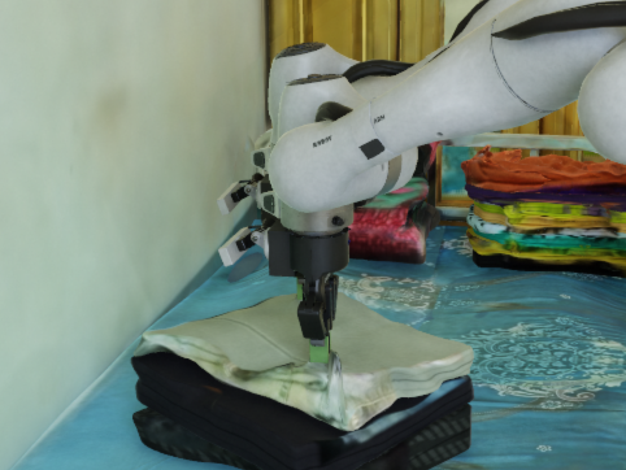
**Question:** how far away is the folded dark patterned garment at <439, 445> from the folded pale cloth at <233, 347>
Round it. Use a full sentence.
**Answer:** The straight-line distance between the folded pale cloth at <233, 347> and the folded dark patterned garment at <439, 445> is 0.3 meters.

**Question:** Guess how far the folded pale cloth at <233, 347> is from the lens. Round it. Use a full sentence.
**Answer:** The camera is separated from the folded pale cloth at <233, 347> by 1.6 meters.

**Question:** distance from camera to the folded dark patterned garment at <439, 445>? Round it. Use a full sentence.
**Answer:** The camera is separated from the folded dark patterned garment at <439, 445> by 1.6 meters.

